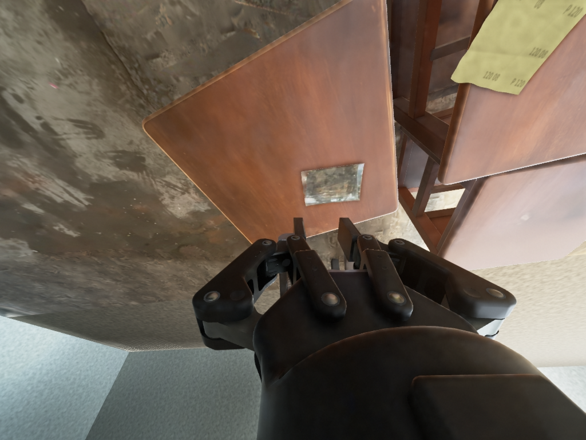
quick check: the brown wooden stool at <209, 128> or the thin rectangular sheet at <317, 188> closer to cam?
The brown wooden stool

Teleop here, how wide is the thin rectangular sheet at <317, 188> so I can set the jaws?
12.7 centimeters

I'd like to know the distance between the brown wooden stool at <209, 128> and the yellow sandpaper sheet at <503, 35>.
44.0 centimeters

